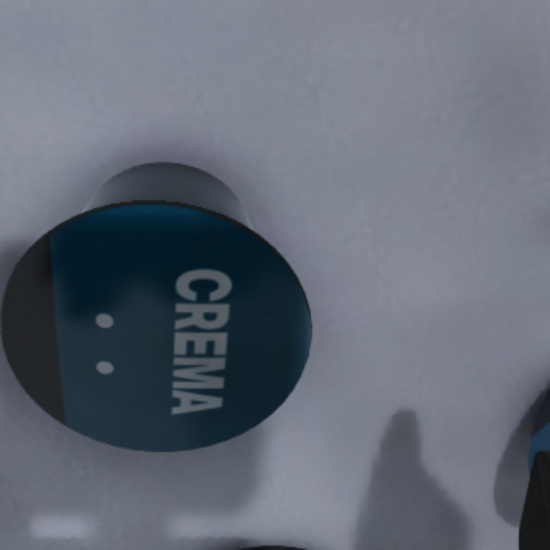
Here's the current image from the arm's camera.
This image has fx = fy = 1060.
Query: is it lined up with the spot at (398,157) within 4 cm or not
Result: yes
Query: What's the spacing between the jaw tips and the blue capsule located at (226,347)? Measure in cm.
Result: 2.2
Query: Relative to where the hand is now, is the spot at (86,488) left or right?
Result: left
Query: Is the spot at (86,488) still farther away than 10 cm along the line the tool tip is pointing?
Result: no
